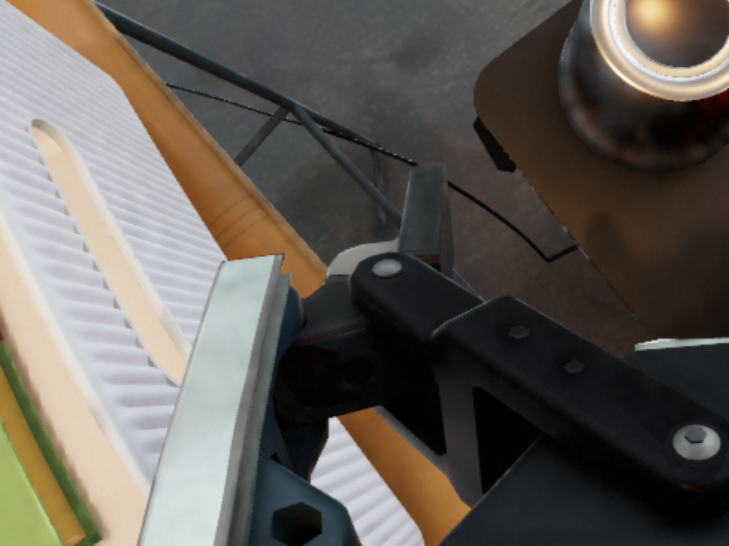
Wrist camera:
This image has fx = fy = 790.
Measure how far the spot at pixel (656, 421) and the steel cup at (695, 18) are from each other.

0.185 meters

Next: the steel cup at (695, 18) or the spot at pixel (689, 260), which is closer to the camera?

The steel cup at (695, 18)

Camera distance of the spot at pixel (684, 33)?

0.220 meters

